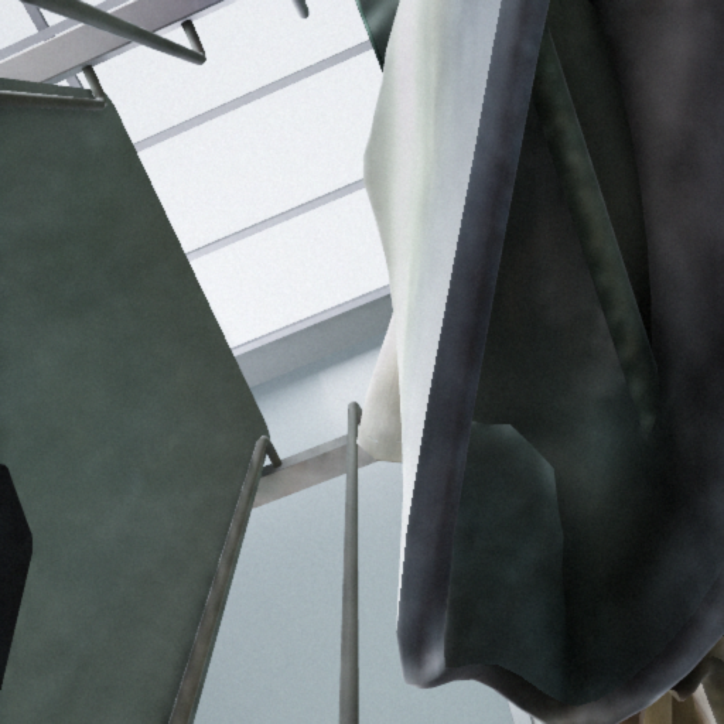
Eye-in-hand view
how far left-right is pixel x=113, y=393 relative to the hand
That's 16.2 centimeters left.

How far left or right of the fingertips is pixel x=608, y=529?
Something like 5.4 centimeters right.

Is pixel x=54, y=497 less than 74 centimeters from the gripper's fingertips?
yes

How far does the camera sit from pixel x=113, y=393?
It's roughly 49.9 centimeters from the lens.

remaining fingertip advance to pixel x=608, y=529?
I'd say 6.9 centimeters.

